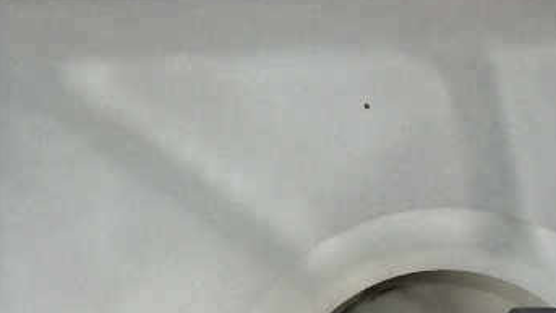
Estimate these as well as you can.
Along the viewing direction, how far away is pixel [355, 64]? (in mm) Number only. 288
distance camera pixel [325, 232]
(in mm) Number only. 269
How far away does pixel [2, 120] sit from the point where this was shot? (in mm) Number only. 277
